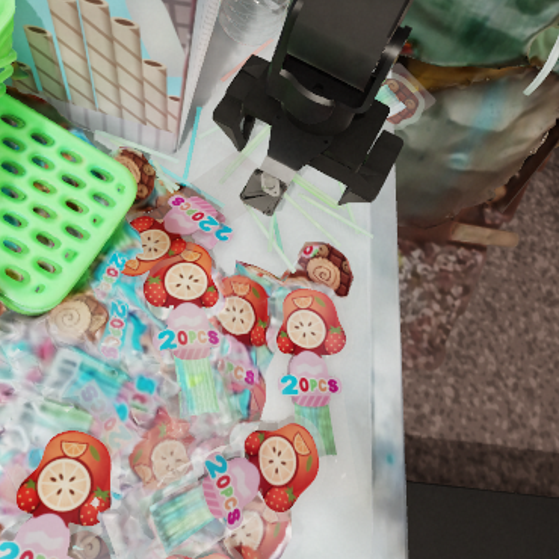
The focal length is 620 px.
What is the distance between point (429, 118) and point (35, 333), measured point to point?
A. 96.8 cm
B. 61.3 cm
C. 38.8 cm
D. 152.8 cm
B. 61.3 cm
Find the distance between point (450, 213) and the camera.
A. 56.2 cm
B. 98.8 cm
B. 98.8 cm
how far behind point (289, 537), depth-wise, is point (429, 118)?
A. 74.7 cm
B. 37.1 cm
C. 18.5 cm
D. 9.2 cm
B. 37.1 cm
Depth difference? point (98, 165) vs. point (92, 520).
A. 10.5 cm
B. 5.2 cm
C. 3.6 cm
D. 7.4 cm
D. 7.4 cm
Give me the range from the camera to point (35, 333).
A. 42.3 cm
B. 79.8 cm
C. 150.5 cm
A. 42.3 cm
